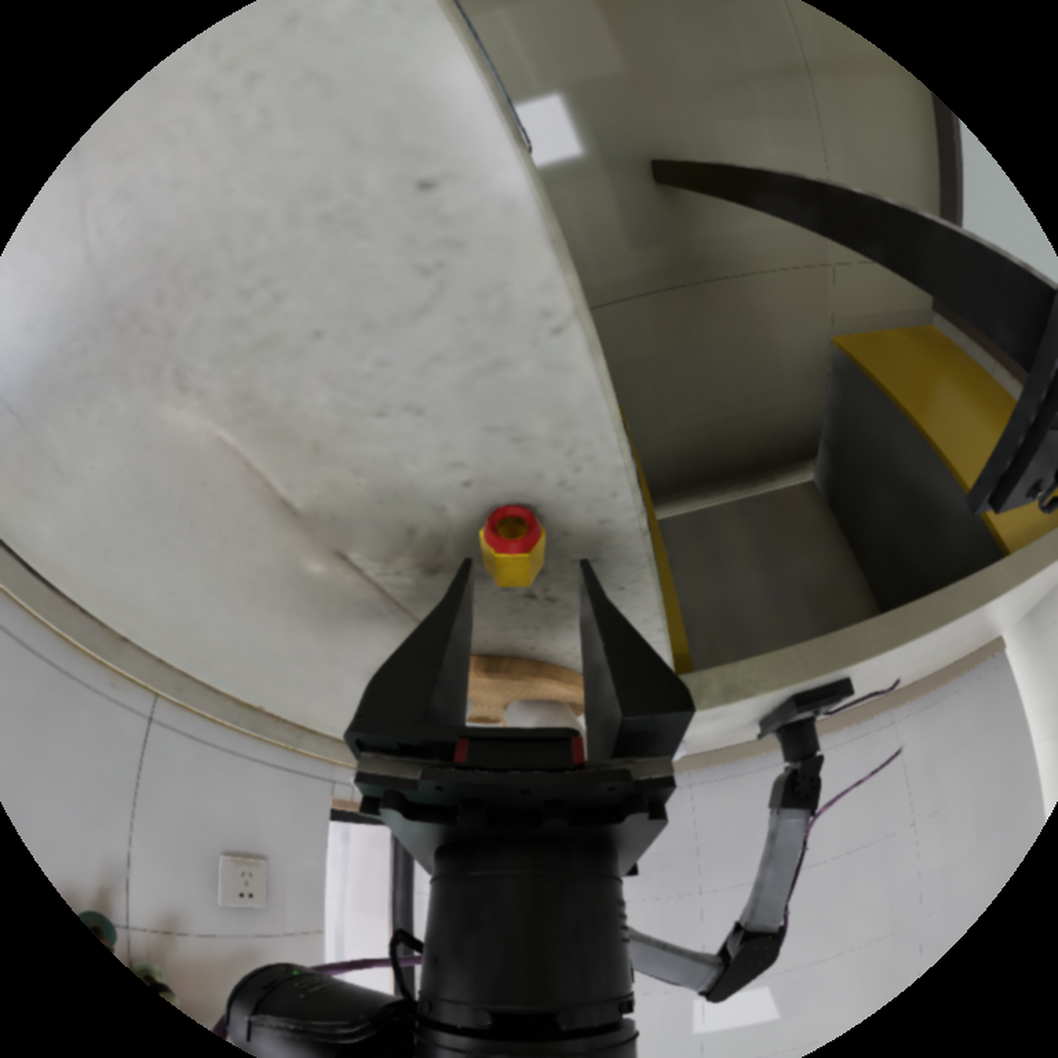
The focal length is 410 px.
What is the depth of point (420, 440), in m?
0.131
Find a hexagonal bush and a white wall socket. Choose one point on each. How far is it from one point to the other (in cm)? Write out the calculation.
Hexagonal bush: at (511, 525), depth ≈ 15.9 cm
White wall socket: at (234, 875), depth ≈ 32.0 cm
Gap in the image plane ≈ 63.8 cm
Depth gap = 32.0 − 15.9 = 16.1 cm
Total distance = √(gap in the image plane² + depth gap²) = √(63.8² + 16.1²) = 65.8 cm
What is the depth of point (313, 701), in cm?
41.0
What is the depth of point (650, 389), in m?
0.991
